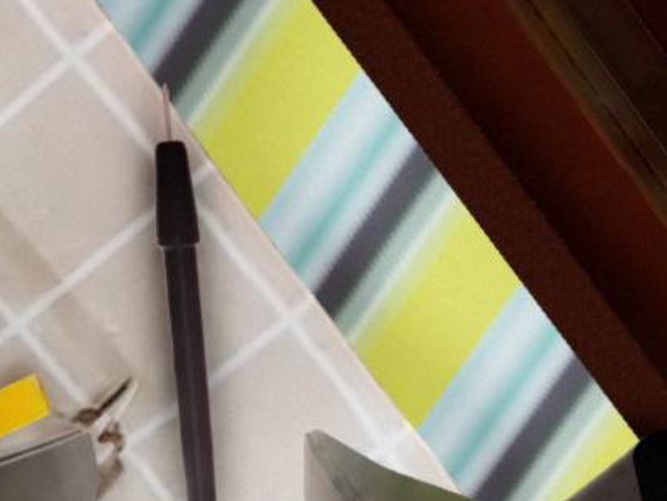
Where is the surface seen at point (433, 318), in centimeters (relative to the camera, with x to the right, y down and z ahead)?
(5.4, 3.7, 38.7)

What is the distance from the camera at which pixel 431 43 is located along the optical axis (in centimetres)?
54.6

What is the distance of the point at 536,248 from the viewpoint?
1.822 feet

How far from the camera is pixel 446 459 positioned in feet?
1.29

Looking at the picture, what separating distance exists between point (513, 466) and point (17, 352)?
0.31 metres

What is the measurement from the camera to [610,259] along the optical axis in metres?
0.53

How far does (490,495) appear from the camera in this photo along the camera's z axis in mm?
398

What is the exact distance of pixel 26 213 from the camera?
0.511 ft

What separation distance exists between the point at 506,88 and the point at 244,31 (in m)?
0.20

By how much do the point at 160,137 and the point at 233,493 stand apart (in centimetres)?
8.7

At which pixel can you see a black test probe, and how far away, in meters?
[183, 301], 0.151 meters

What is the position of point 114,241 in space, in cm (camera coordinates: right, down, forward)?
(-5.2, -0.2, 15.8)

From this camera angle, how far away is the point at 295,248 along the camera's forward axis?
0.38 m

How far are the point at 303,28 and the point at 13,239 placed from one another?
24.9cm

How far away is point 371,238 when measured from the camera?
0.38 metres
